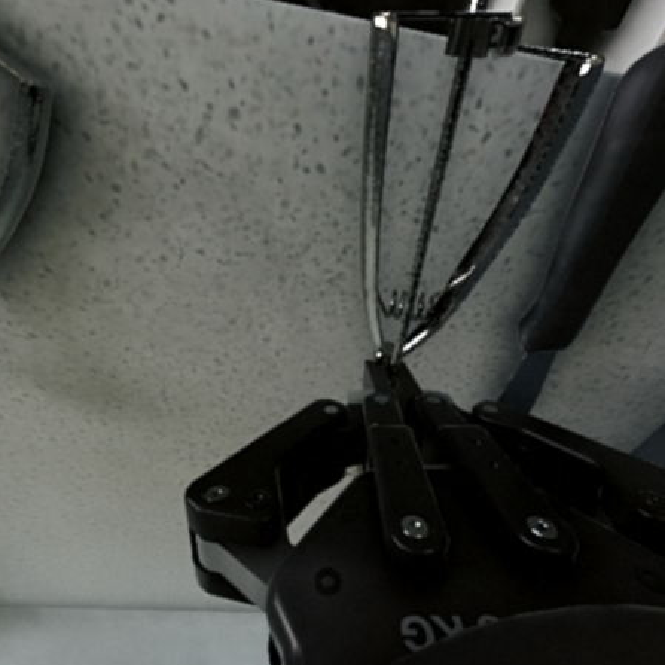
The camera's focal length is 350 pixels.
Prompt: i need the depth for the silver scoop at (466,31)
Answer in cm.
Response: 8.5

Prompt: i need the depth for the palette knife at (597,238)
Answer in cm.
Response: 15.5

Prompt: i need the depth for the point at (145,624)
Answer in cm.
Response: 44.8

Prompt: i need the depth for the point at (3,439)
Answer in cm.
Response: 24.1

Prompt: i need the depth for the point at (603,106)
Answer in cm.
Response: 14.2

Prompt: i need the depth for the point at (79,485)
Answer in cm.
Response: 28.0

